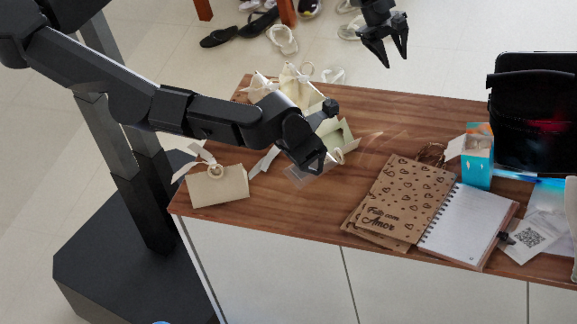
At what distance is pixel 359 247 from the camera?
5.927 feet

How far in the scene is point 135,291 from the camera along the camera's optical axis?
8.733 ft

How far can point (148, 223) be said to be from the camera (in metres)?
2.62

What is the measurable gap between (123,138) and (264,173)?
57.7cm

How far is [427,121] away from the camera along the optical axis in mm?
2001

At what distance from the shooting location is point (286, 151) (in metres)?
1.71

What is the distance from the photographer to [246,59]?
3.69m

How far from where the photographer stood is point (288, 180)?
1959 mm

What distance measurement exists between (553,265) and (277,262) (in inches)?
23.66

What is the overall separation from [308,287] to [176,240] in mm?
853

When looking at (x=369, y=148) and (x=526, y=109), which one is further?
(x=369, y=148)

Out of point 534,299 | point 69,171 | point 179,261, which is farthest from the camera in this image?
point 69,171

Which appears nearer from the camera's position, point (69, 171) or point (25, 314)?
point (25, 314)

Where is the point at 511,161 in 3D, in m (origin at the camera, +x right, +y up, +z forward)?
(0.457, 0.001, 1.834)

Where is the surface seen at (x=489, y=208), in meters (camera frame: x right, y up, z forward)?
(0.399, -0.092, 1.781)

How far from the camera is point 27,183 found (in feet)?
11.27

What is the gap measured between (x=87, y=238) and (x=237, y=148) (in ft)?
3.22
